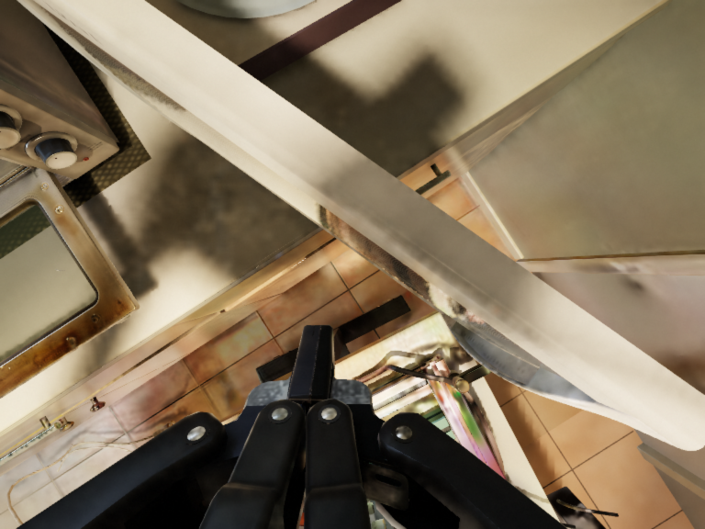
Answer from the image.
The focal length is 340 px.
which nearer the point at <526, 61> vs the point at <393, 503>: the point at <393, 503>
range to the point at <267, 41>: 38.8 cm
estimated 3D distance, the point at <267, 41> to the point at <473, 315>: 38.0 cm
the point at <606, 465> depth estimate: 134.8 cm
the point at <473, 315> compared to the point at <659, 14>, nearer: the point at <473, 315>
point-to-point distance the point at <526, 61>–the point at <490, 307>: 44.5 cm
straight-line distance the point at <606, 465> to the point at <393, 503>: 176.3 cm
